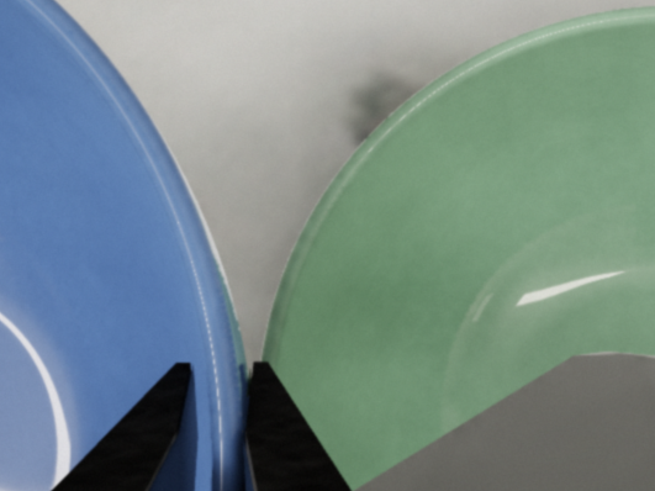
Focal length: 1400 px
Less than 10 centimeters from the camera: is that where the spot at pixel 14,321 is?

No

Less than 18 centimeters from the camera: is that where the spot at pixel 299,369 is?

No

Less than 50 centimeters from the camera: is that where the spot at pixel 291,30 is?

Yes

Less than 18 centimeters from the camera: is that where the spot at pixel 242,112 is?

No

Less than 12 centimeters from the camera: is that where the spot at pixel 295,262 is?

No

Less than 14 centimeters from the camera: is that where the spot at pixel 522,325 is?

No

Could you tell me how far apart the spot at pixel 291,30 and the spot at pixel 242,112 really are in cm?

Roughly 2.1 centimeters

